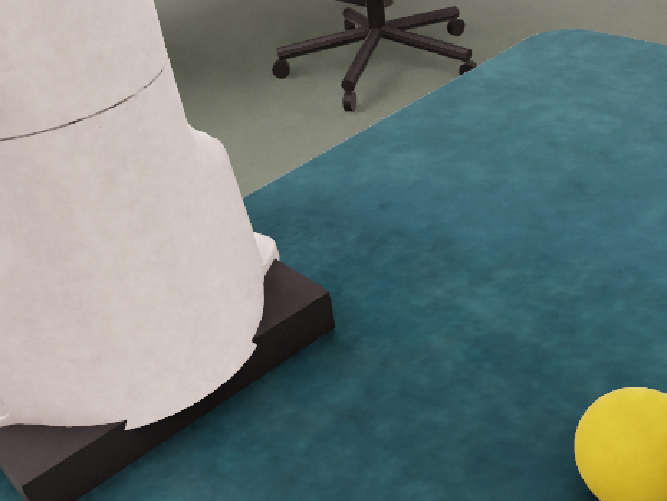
Of the point at 634,209 and the yellow ball at 628,452, the shallower in depth is the yellow ball at 628,452.
The distance from the camera to the point at 615,161 is 547 mm.
From the camera, the point at 394,213 is more distant than the point at 187,432 by 134 mm.
The Euclidean distance from the point at 144,232 to the yellow ball at 628,452 measures 210 mm.
From the lens, the point at 397,300 is about 459 mm away.
The point at 171,215 has a depth from the camera of 357 mm.
Between the point at 397,300 and the point at 615,161, the distance is 197 mm.
The estimated depth of the point at 144,232 from the camera is 348 mm.
